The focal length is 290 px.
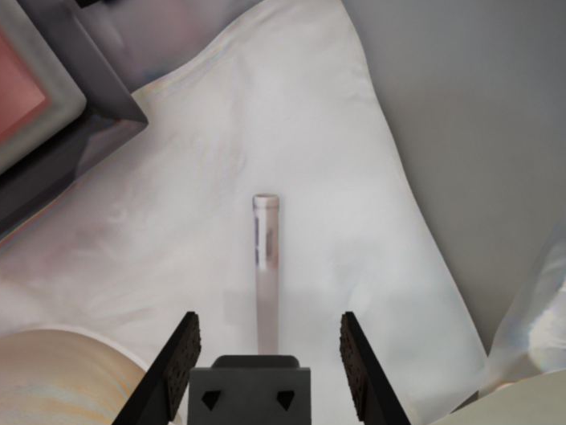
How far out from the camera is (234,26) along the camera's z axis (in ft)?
0.533

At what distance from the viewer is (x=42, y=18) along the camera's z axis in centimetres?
12.1

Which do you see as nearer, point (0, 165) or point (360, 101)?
point (0, 165)

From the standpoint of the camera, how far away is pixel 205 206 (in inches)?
7.24

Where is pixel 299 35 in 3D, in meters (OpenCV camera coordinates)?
(0.009, -0.097, 0.163)

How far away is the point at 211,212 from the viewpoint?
185mm

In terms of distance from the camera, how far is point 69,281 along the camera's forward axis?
195 mm

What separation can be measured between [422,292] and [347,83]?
0.469 ft

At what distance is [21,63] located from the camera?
0.101 metres

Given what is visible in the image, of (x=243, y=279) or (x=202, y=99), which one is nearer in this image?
(x=202, y=99)

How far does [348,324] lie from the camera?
157mm

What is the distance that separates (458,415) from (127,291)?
0.773ft

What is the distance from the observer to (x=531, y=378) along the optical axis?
214mm

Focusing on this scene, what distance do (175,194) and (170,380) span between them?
0.103 meters

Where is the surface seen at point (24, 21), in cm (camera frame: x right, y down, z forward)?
(-9.3, -6.9, 10.7)

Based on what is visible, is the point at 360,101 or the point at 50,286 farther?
the point at 50,286

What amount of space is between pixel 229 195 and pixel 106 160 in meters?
0.076
